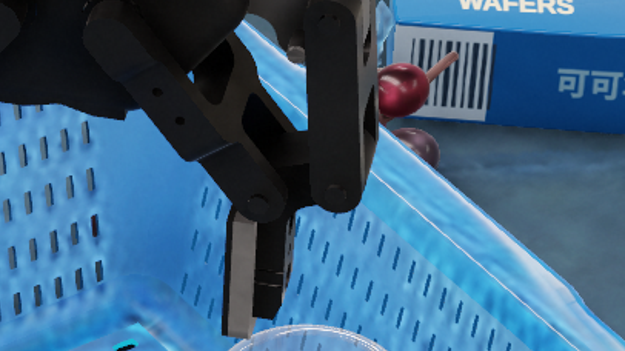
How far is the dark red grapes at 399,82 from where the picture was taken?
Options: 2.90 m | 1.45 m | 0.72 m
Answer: 1.45 m
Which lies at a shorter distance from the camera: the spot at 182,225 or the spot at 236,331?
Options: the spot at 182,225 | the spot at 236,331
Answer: the spot at 236,331
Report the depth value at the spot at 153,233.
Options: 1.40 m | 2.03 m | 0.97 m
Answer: 1.40 m
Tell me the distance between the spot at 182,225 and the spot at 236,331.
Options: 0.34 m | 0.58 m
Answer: 0.34 m
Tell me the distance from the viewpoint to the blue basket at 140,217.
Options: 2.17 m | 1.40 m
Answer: 1.40 m
